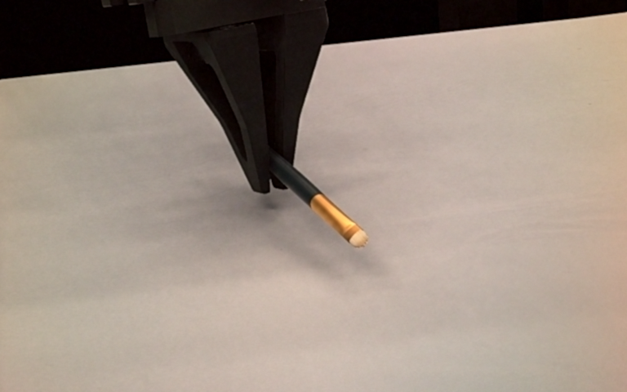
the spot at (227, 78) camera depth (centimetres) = 68.5
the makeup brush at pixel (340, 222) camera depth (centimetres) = 65.7
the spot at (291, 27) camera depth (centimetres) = 68.7
